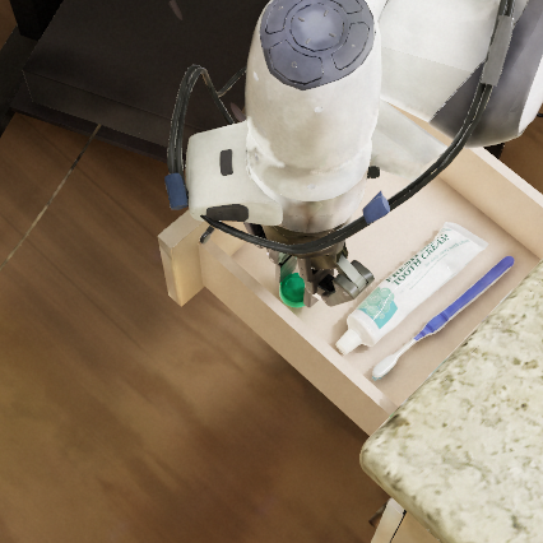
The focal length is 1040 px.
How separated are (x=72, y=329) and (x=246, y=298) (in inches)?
33.23

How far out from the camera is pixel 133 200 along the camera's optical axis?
1806 millimetres

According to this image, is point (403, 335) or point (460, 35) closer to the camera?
point (460, 35)

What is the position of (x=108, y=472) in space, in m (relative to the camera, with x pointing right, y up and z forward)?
(-0.246, -0.304, 1.590)

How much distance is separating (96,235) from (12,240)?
0.450 feet

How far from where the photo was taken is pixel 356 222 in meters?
0.744

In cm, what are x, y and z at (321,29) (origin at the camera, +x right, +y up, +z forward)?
(3.0, 14.2, 62.3)

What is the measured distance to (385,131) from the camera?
2.607 feet

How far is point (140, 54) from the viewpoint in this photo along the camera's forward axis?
5.770ft

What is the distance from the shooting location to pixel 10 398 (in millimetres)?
1643

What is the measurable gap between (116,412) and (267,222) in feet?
3.099

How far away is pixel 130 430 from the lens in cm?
162.1

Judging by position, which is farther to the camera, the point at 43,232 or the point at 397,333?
the point at 43,232

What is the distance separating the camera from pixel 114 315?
1.708 m

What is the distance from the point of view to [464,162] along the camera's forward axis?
973 mm

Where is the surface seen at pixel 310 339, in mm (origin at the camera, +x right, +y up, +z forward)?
(32, -57, 865)

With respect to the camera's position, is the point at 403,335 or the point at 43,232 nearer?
the point at 403,335

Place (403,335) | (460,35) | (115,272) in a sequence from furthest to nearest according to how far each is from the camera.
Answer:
1. (115,272)
2. (403,335)
3. (460,35)

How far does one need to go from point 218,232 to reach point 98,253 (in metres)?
0.869

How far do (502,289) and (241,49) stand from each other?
3.038 feet

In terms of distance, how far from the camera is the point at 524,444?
2.472 feet

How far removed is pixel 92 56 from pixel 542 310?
114.3cm

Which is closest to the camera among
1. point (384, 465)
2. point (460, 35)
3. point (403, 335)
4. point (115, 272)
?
point (460, 35)
